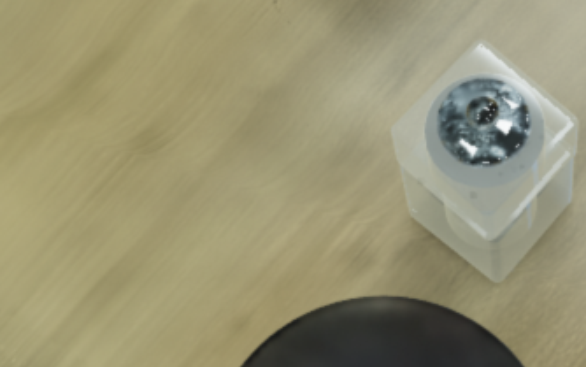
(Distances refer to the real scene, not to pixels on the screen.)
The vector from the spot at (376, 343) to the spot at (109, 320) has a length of 26.4 cm.
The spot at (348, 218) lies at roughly 63.9 cm from the camera.
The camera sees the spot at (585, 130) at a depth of 63.8 cm.
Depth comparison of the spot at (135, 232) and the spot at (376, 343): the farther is the spot at (135, 232).
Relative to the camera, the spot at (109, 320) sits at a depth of 63.8 cm.
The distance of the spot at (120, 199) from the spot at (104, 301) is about 3.4 cm.
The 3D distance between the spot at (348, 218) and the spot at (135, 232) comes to 6.8 cm.
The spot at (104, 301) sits 64.0 cm from the camera.
